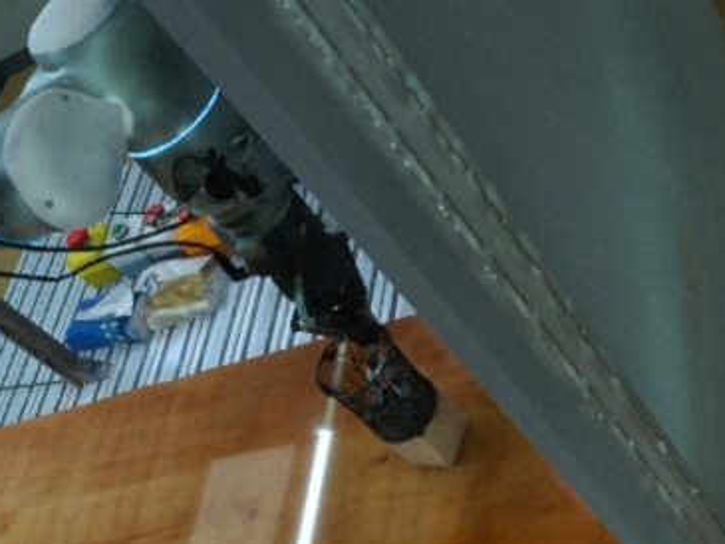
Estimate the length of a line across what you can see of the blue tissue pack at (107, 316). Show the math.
Physical span ≈ 8.5 cm
Edge pixels: (104, 293), (112, 347)
Span in pixels = √((112 - 104)² + (347 - 293)²) = 55 px
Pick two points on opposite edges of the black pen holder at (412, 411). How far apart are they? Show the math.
Physical span ≈ 7.8 cm
Edge pixels: (351, 411), (406, 357)
Span in pixels = √((406 - 351)² + (411 - 357)²) = 77 px
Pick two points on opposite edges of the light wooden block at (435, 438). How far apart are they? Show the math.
Physical span ≈ 7.8 cm
Edge pixels: (414, 464), (459, 411)
Span in pixels = √((459 - 414)² + (464 - 411)²) = 70 px
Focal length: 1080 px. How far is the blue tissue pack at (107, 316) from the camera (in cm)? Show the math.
Depth = focal length × physical span / span in pixels = 1080 × 8.5 / 55 = 166.9 cm
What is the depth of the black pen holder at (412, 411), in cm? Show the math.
Depth = focal length × physical span / span in pixels = 1080 × 7.8 / 77 = 109.4 cm
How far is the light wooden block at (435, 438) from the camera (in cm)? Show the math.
Depth = focal length × physical span / span in pixels = 1080 × 7.8 / 70 = 120.3 cm
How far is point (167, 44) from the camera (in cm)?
83.5
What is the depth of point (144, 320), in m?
1.614
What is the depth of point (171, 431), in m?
1.452
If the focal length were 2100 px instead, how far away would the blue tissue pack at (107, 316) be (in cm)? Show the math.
Depth = focal length × physical span / span in pixels = 2100 × 8.5 / 55 = 324.5 cm
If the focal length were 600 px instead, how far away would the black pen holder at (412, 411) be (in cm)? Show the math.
Depth = focal length × physical span / span in pixels = 600 × 7.8 / 77 = 60.8 cm
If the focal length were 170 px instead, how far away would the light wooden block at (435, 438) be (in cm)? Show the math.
Depth = focal length × physical span / span in pixels = 170 × 7.8 / 70 = 18.9 cm
